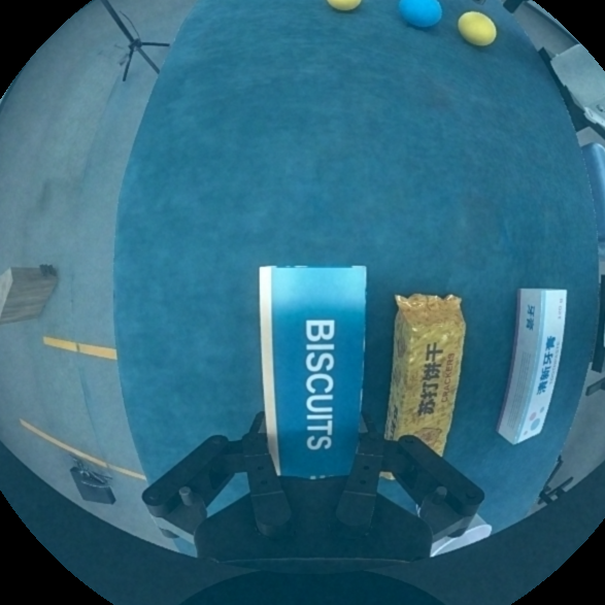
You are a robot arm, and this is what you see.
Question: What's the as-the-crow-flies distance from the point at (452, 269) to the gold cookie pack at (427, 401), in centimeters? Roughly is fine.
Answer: 13

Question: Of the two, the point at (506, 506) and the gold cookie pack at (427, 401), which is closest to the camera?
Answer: gold cookie pack at (427, 401)

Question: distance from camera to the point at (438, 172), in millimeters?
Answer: 205

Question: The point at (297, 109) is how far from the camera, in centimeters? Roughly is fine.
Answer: 20

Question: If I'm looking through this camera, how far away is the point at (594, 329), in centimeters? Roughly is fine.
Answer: 22

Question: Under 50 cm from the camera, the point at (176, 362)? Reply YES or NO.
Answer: YES

